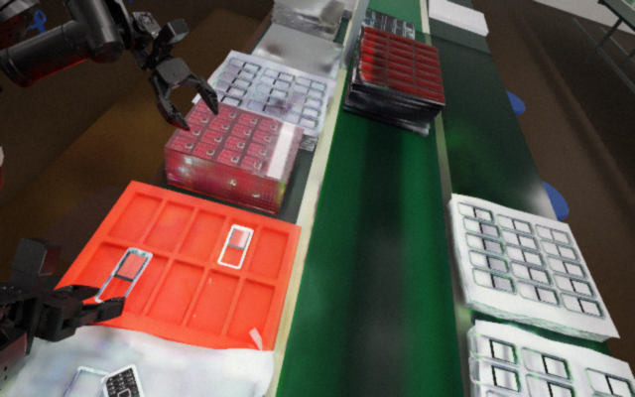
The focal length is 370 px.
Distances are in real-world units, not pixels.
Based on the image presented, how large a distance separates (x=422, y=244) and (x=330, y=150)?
18.04 inches

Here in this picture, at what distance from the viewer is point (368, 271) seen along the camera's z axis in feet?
3.317

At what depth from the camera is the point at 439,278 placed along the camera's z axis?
1.053m

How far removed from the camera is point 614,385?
0.894 metres

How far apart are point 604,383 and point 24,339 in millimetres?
1169

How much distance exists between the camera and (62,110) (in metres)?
2.196

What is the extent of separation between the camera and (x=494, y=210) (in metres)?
1.230

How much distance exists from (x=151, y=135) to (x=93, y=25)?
62.04 inches

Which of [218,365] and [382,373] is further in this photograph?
[382,373]

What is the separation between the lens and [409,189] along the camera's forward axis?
1284 millimetres

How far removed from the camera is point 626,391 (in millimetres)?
892

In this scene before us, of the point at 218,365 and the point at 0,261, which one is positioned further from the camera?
the point at 0,261

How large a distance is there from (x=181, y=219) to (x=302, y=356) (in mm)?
456

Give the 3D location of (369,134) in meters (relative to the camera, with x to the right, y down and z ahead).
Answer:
(0.203, -0.250, 1.447)

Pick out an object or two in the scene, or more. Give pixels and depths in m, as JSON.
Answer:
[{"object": "black phone keypad", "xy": [123, 381], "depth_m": 0.673}]

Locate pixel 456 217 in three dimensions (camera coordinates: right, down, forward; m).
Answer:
(0.438, 0.061, 1.164)

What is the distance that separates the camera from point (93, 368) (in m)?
0.679

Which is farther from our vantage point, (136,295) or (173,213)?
(173,213)
